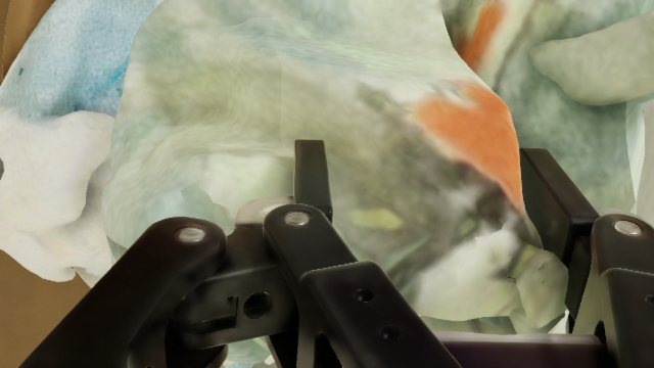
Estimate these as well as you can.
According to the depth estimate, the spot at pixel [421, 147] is 15.2cm from the camera.
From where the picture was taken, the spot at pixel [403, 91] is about 15.8cm away.
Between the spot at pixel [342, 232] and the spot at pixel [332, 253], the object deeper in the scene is the spot at pixel [342, 232].
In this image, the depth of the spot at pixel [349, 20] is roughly 19.1cm.
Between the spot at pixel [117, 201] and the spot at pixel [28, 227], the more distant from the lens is the spot at pixel [28, 227].
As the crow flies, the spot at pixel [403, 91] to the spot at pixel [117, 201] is 8.3cm.
